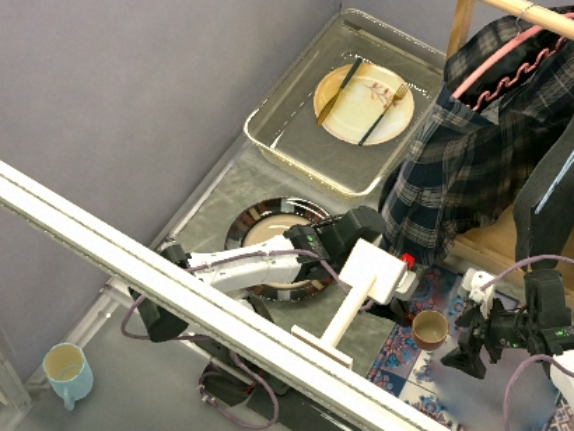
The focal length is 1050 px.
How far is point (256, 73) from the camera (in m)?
2.115
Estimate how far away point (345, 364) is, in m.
0.871
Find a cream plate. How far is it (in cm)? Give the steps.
Location: (377, 97)
Edges: (341, 90), (404, 129)
Span in pixels = √((404 − 341)² + (129 − 90)²) = 74 px
Actual span ≈ 16.2 cm
Distance = focal length × actual span / span in pixels = 1050 × 16.2 / 74 = 229.9 cm
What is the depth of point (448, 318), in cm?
195.4
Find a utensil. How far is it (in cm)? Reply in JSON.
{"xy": [349, 74], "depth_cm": 221.1}
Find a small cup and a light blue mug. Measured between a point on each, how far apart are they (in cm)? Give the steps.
Small cup: at (426, 333), depth ≈ 179.3 cm
Light blue mug: at (66, 363), depth ≈ 186.6 cm
Gap in the image plane ≈ 63.2 cm
Depth gap = 186.6 − 179.3 = 7.3 cm
Straight-line distance = √(gap in the image plane² + depth gap²) = √(63.2² + 7.3²) = 63.6 cm
